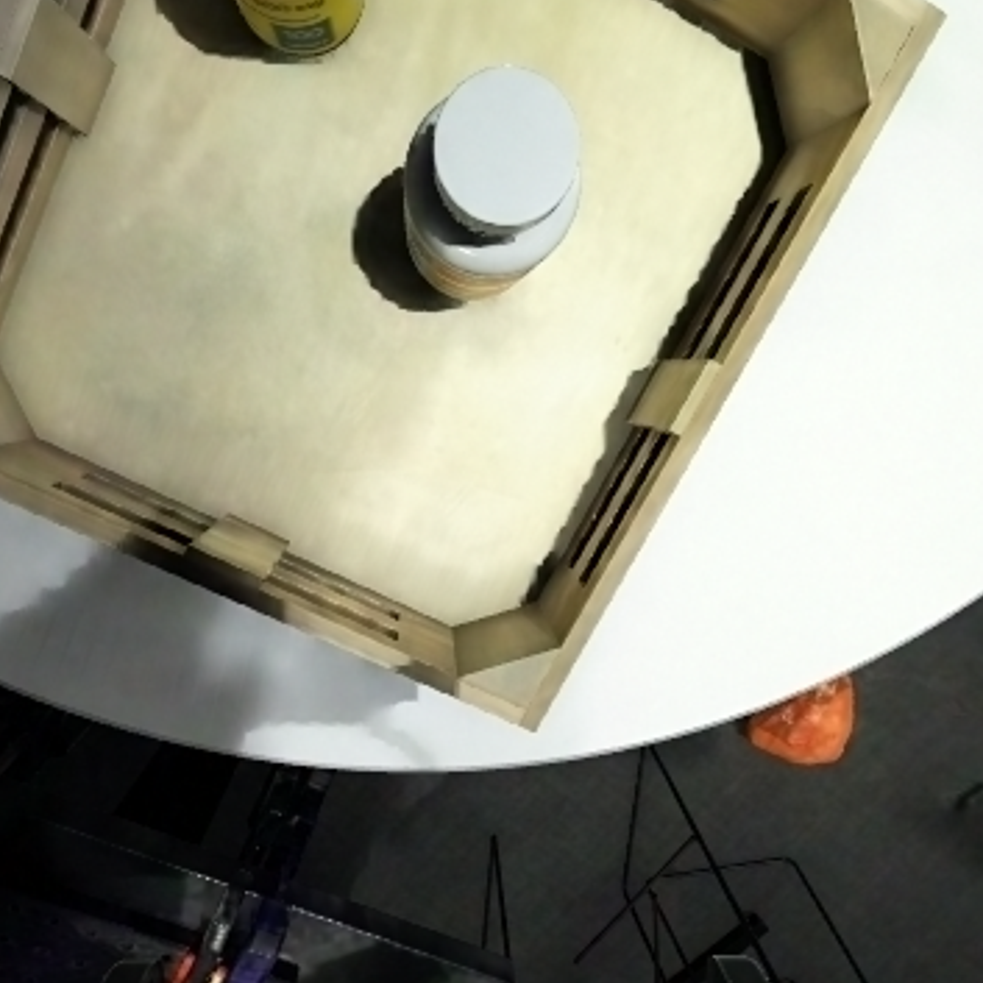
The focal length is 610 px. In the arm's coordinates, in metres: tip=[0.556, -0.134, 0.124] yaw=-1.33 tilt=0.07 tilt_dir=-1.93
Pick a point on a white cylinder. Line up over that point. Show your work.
White cylinder: pixel (519, 135)
Spot straight below the gripper: (423, 581)
Offset right in the image ≈ 0.026 m
Offset up in the image ≈ 0.161 m
Image right, in the arm's axes = (cos(yaw), sin(yaw)) = (cos(-1.33), sin(-1.33)) = (0.238, -0.971)
Image up, in the arm's axes = (-sin(yaw), cos(yaw)) = (0.971, 0.238)
Move = offset right × image right + offset up × image up = 0.026 × (0.238, -0.971) + 0.161 × (0.971, 0.238) = (0.163, 0.013) m
Goal = tip + move = (0.556, -0.134) + (0.163, 0.013) = (0.719, -0.121) m
Length of the move = √(0.163² + 0.013²) = 0.164 m
Lined up to begin with (within 0.02 m)? 0.164 ≥ 0.02, so no
